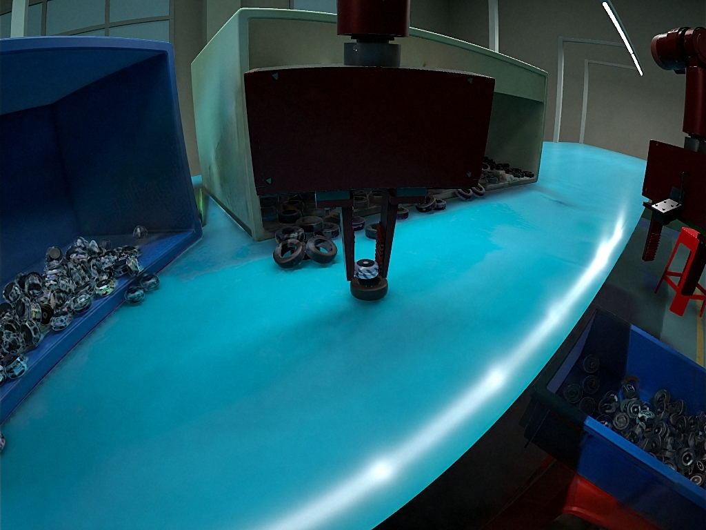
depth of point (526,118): 75.1 cm
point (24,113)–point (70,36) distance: 29.6 cm
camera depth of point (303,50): 35.7 cm
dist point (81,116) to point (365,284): 50.9 cm
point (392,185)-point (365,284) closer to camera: point (392,185)
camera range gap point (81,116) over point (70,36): 19.1 cm
